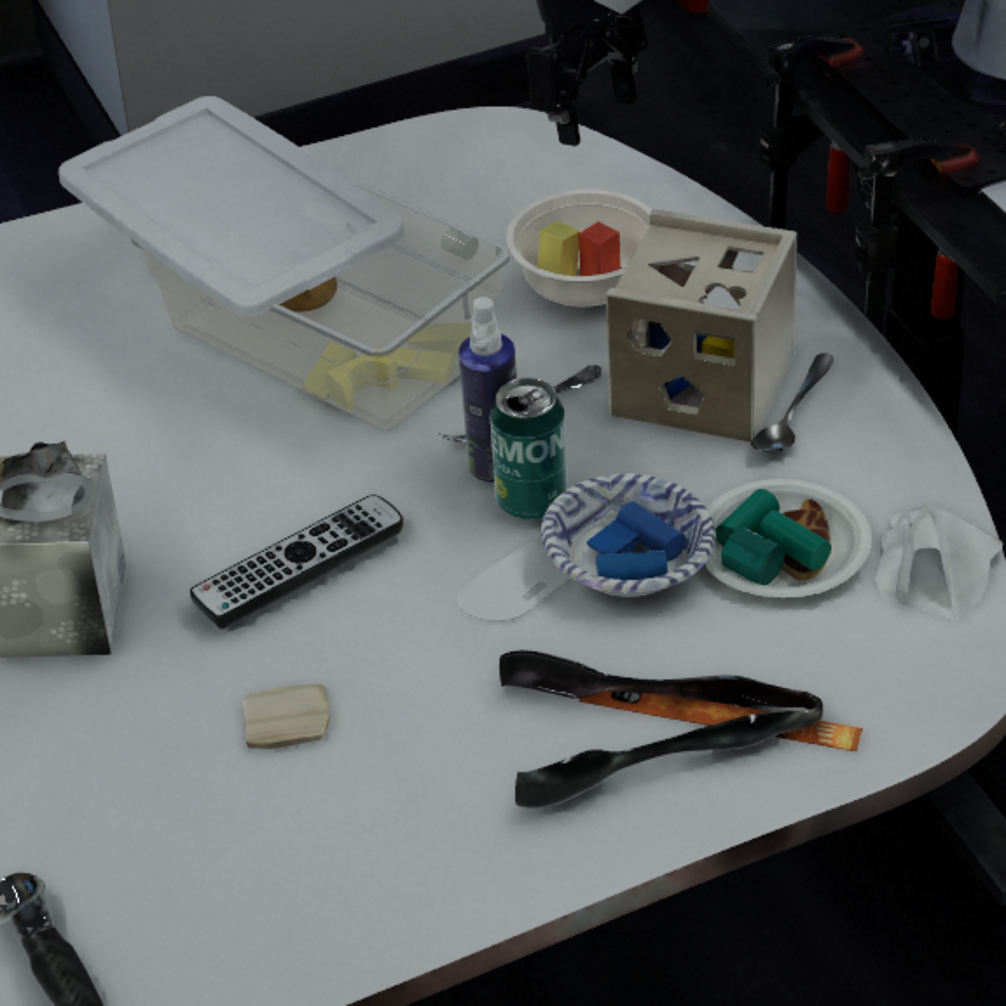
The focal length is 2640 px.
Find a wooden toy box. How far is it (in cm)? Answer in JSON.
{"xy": [757, 322], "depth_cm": 234.2}
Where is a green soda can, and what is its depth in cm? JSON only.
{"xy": [538, 420], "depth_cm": 229.4}
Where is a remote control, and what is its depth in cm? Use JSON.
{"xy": [311, 558], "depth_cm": 232.0}
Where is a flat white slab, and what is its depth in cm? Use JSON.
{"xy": [488, 603], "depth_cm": 229.1}
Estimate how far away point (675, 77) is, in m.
4.294
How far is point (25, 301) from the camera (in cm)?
268.7
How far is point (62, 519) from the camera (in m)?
2.221
